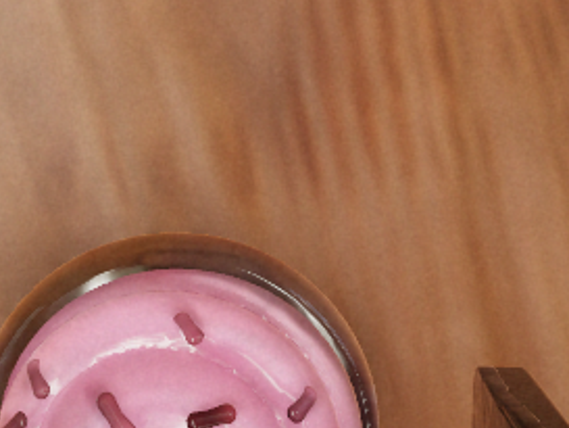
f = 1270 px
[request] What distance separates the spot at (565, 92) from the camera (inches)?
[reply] 7.1 in
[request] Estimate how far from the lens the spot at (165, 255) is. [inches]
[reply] 5.9 in
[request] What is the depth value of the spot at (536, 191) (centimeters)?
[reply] 18.3 cm
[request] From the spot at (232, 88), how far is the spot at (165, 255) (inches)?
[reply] 1.4 in
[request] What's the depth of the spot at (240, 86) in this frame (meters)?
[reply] 0.177 m
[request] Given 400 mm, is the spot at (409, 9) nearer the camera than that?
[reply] yes
